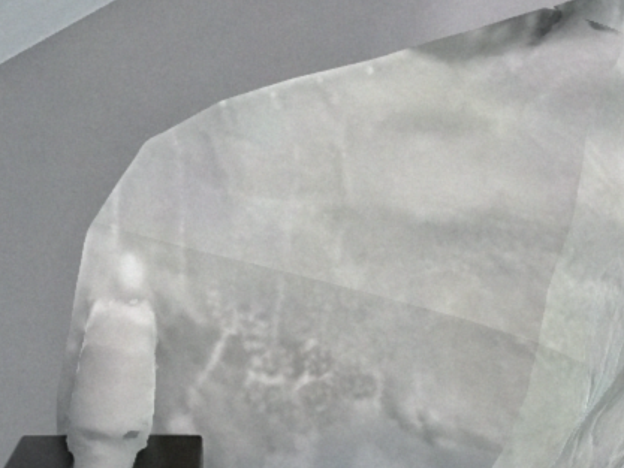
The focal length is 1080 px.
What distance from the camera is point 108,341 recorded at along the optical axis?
0.117 m

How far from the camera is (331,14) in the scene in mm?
218

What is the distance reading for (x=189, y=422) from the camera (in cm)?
12.3

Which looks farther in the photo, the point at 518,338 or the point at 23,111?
the point at 23,111

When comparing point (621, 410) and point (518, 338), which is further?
point (621, 410)

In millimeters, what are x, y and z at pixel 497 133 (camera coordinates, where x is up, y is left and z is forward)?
(11, -20, 121)

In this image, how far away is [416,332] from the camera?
119mm

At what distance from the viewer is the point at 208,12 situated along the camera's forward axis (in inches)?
8.48

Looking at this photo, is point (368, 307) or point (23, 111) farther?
point (23, 111)

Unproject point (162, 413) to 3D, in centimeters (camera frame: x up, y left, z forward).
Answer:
(-2.1, 1.7, 12.4)

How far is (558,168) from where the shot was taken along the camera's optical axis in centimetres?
12.0

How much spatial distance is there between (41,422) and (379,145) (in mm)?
108

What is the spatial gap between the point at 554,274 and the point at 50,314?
116 mm

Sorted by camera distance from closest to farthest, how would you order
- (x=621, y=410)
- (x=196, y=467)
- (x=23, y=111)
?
(x=196, y=467) < (x=621, y=410) < (x=23, y=111)

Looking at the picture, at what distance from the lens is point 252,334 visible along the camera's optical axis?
0.122 metres

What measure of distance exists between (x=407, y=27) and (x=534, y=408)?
0.117 m

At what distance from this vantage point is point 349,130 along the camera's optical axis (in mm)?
125

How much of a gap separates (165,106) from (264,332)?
3.94 inches

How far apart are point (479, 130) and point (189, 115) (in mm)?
100

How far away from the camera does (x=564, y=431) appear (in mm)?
125

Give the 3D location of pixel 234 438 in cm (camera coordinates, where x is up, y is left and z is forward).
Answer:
(-2.3, 0.9, 12.2)

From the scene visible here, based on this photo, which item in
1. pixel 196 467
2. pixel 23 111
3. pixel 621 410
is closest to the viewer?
pixel 196 467

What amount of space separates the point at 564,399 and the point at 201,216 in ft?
0.151
